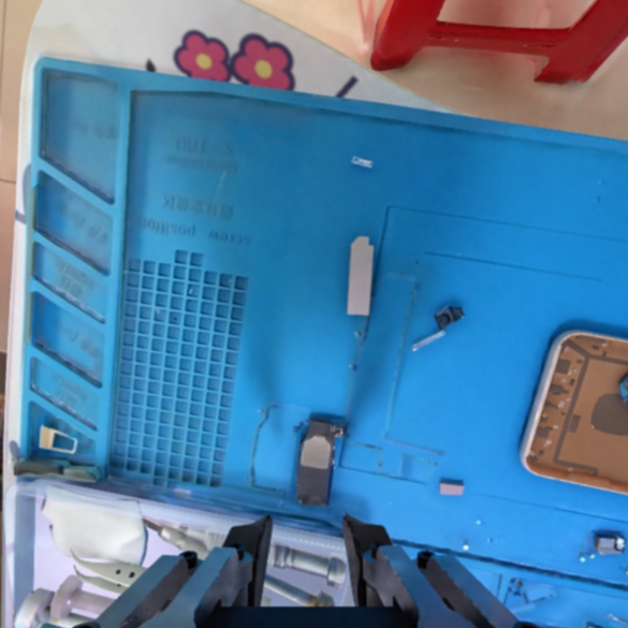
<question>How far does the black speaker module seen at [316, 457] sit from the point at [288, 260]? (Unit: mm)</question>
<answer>103 mm</answer>
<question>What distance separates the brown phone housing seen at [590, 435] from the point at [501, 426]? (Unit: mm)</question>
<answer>42 mm</answer>
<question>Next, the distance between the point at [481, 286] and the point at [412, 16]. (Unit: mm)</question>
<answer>419 mm</answer>
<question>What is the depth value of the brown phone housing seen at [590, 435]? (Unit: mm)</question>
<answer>203 mm</answer>
